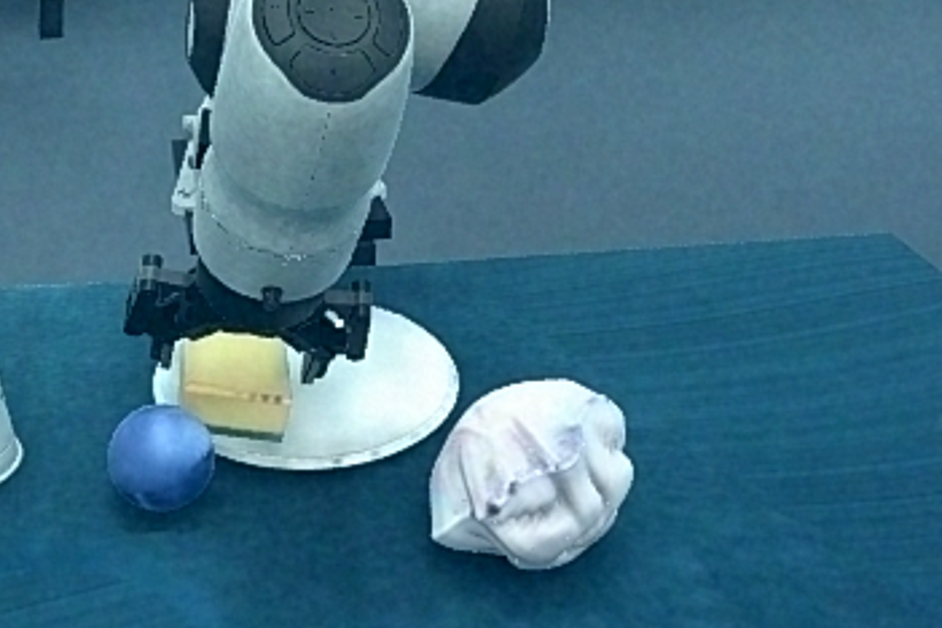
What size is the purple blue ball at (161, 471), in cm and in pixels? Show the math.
True size ≈ 6.1 cm
Edges: (161, 403), (161, 509)
Apparent size = 509 - 403 = 106 px
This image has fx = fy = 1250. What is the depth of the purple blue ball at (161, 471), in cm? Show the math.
Depth = focal length × true size / apparent size = 1250 × 6.1 / 106 = 71.9 cm
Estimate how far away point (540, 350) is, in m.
0.908
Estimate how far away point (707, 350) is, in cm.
91.0
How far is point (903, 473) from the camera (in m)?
0.784
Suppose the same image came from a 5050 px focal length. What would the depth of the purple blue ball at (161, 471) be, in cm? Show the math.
Depth = focal length × true size / apparent size = 5050 × 6.1 / 106 = 290.6 cm
